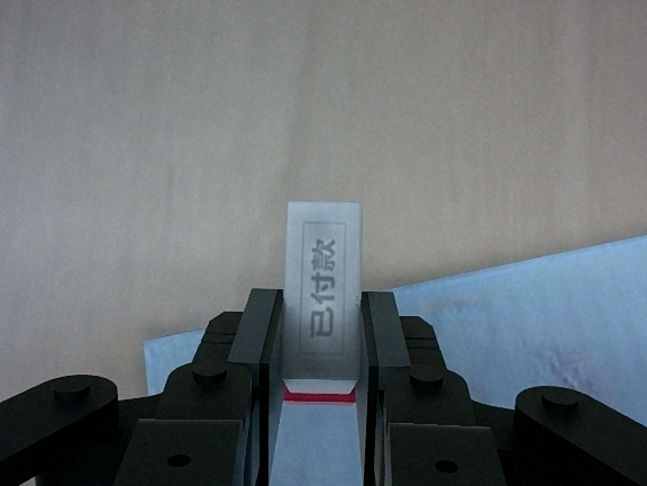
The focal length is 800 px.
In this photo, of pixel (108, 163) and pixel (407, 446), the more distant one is pixel (108, 163).
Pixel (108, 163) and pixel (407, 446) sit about 19 cm from each other.
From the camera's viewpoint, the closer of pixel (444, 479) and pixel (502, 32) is pixel (444, 479).
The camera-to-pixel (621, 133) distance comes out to 26 cm.
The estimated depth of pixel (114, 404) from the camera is 11 cm.
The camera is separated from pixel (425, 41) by 27 cm.
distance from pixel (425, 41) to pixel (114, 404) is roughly 19 cm
